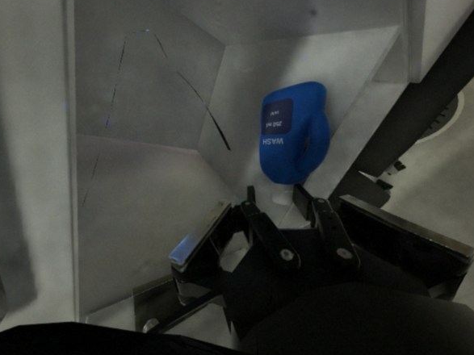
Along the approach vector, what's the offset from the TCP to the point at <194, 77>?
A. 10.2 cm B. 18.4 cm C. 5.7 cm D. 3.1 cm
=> B
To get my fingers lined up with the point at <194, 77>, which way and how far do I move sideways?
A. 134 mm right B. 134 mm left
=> B
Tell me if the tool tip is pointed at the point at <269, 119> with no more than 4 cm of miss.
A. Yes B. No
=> B
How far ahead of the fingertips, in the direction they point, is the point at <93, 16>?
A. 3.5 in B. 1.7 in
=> A
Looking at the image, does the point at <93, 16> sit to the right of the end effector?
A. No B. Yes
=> A
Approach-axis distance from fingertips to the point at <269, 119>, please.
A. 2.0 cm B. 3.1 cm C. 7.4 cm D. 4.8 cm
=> A
